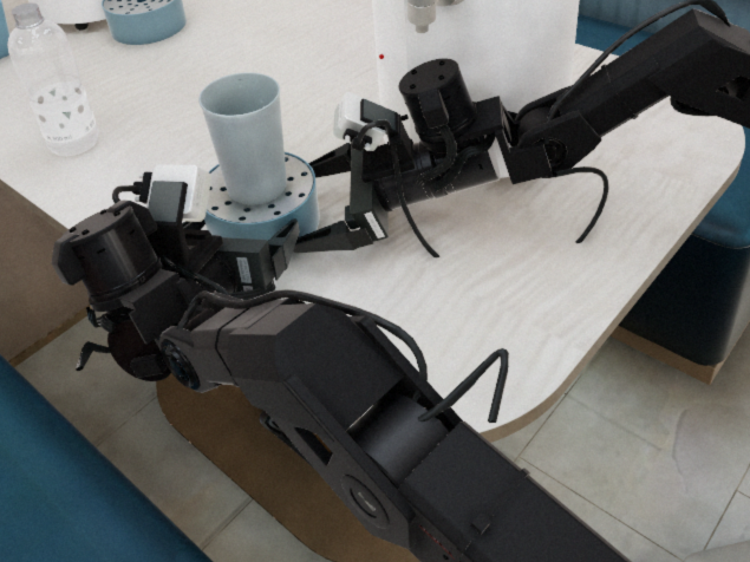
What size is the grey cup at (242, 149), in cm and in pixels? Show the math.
True span ≈ 12.6 cm
Edge pixels: (237, 73), (247, 204)
Apparent span = √((247 - 237)² + (204 - 73)²) = 131 px
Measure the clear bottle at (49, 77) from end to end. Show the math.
True span ≈ 16.1 cm
Edge pixels: (31, 28), (79, 154)
Apparent span = √((79 - 31)² + (154 - 28)²) = 135 px
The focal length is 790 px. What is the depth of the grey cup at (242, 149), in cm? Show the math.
Distance = focal length × true span / apparent span = 790 × 12.6 / 131 = 76.0 cm
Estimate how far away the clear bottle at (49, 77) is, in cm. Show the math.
Distance = focal length × true span / apparent span = 790 × 16.1 / 135 = 94.2 cm
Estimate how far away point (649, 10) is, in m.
1.676
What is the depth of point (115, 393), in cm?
159.8
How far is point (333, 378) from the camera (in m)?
0.416
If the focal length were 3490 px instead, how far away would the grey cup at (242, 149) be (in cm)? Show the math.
Distance = focal length × true span / apparent span = 3490 × 12.6 / 131 = 335.7 cm
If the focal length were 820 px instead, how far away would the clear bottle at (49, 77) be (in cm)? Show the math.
Distance = focal length × true span / apparent span = 820 × 16.1 / 135 = 97.8 cm
